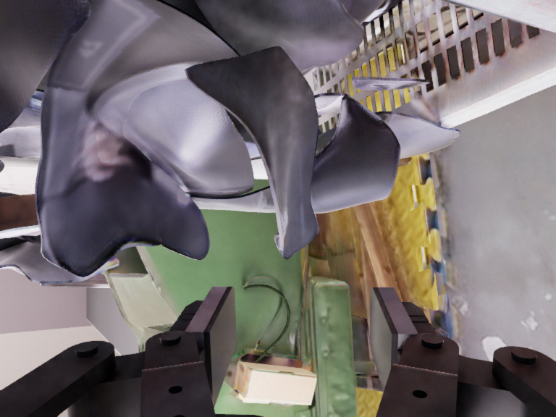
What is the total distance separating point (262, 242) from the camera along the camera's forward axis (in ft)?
2.414

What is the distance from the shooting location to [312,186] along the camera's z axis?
32.0cm

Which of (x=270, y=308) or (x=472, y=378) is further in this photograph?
(x=270, y=308)

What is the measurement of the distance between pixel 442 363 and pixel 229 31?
0.232m

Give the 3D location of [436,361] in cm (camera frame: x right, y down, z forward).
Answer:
(3.4, 3.3, 10.4)

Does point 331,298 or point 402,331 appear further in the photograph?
point 331,298

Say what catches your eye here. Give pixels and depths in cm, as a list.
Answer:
- white perforated basket [538, 72]: 31.2 cm
- dark grey curved sheet [137, 100]: 25.2 cm

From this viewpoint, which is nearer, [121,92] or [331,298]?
[121,92]

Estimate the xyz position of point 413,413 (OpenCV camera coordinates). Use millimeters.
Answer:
(22, 33, 78)

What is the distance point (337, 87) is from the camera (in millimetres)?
819

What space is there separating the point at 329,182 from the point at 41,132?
184 millimetres

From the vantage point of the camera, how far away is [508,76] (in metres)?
0.333

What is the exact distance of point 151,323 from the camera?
3.032 feet

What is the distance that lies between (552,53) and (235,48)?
0.661ft

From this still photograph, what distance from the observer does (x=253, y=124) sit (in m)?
0.183

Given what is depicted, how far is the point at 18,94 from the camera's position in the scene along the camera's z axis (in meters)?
0.194

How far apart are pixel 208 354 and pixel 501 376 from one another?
69mm

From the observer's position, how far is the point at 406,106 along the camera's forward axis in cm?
42.8
